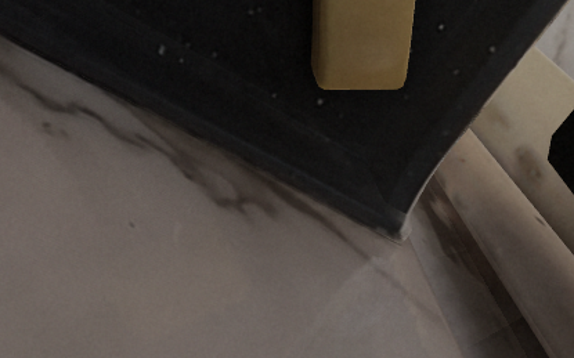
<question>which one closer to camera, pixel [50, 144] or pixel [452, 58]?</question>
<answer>pixel [50, 144]</answer>
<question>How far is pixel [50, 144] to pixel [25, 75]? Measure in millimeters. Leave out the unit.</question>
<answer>54</answer>
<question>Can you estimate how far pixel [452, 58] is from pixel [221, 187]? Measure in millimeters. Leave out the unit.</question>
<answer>151</answer>
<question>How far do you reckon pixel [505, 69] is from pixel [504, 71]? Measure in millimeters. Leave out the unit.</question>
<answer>1</answer>
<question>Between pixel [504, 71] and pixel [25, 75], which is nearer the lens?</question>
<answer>pixel [25, 75]</answer>
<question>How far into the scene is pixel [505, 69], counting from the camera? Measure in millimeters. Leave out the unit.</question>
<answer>441</answer>
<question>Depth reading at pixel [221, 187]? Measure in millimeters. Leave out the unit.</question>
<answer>390</answer>
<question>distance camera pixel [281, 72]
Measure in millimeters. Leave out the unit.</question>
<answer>448</answer>
